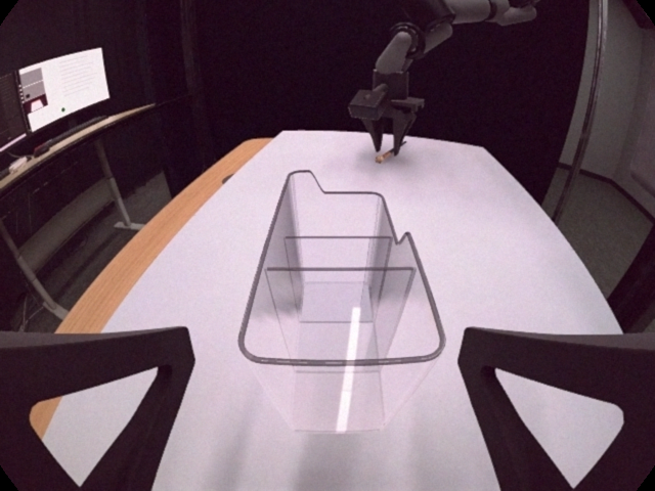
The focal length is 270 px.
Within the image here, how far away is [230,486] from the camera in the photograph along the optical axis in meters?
0.101

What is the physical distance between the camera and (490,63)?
3.157ft

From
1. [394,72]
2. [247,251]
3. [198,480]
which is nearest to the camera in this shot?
[198,480]

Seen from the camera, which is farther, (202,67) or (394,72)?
(202,67)

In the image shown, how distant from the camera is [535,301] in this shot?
197 mm

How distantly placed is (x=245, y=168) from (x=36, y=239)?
1330 mm

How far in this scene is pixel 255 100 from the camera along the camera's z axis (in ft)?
4.446

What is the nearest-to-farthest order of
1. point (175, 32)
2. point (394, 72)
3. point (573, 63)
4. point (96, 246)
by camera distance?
point (394, 72) → point (573, 63) → point (175, 32) → point (96, 246)

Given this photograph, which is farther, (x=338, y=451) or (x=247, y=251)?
(x=247, y=251)

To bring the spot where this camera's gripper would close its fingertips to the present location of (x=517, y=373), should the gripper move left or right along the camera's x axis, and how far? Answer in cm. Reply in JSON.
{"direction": "right", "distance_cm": 4.5}

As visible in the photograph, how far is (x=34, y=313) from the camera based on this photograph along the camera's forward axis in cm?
84.4

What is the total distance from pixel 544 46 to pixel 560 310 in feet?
5.004

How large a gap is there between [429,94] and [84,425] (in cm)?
152.3

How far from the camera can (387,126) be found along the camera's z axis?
1.323 m

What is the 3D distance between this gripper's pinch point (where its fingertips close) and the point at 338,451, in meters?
0.093

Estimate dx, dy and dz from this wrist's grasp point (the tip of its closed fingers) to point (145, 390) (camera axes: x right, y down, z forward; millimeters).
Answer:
(-127, 68, 63)

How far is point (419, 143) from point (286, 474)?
1.955ft

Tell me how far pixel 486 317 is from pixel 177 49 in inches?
73.15

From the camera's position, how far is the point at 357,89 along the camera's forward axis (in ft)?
3.983

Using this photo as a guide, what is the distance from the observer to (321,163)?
1.442 ft

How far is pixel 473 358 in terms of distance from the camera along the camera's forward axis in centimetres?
6.9

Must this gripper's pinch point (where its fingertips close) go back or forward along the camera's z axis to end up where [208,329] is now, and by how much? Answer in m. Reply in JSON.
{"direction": "forward", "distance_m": 0.109}

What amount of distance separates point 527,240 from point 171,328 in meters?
0.352

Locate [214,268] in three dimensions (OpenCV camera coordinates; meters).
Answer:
(-0.107, 0.022, 0.241)

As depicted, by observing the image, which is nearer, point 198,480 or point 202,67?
point 198,480

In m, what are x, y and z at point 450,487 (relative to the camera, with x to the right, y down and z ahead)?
(0.068, 0.133, 0.096)

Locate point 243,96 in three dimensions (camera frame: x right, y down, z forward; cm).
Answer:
(-48.7, -85.9, 135.6)
